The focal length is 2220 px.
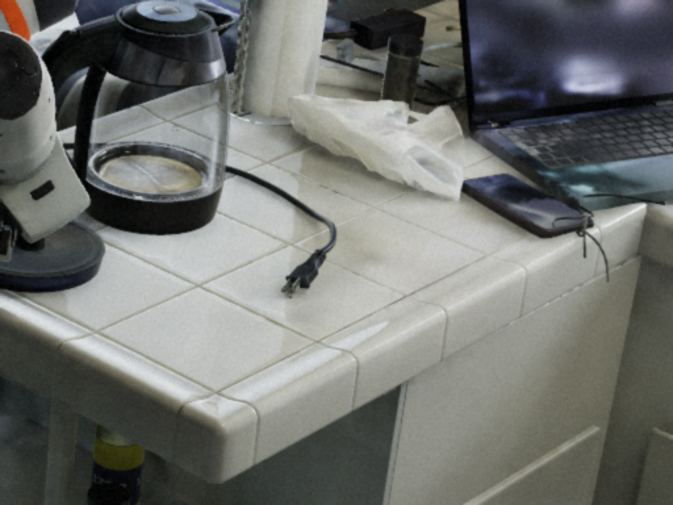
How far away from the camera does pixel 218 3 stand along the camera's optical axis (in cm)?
370.1

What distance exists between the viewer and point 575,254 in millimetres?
2454

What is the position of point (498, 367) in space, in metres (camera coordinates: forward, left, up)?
(2.401, -0.176, -0.125)

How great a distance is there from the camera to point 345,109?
2592 mm

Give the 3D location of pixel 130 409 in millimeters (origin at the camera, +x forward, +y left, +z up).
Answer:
(2052, 190, -145)

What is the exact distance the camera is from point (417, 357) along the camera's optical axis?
2.239 meters

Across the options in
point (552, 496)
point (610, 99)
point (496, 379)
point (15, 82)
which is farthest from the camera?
point (610, 99)

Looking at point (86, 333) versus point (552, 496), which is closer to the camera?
point (86, 333)

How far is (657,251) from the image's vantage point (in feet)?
8.434

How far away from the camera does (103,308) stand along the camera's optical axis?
2182 millimetres

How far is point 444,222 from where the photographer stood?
2.464 metres

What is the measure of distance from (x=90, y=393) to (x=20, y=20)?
0.424 meters

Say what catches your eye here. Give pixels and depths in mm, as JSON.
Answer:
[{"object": "glass kettle", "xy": [154, 101], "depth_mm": 2283}, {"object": "black phone", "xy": [534, 204], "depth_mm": 2511}, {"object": "black power cord", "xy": [316, 259], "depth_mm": 2274}]

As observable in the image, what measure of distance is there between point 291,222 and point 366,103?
0.269 meters

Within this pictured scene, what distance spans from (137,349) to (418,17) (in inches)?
39.86

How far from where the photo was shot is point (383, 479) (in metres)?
2.289

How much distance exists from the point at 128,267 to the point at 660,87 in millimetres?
869

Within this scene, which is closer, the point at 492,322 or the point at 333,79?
the point at 492,322
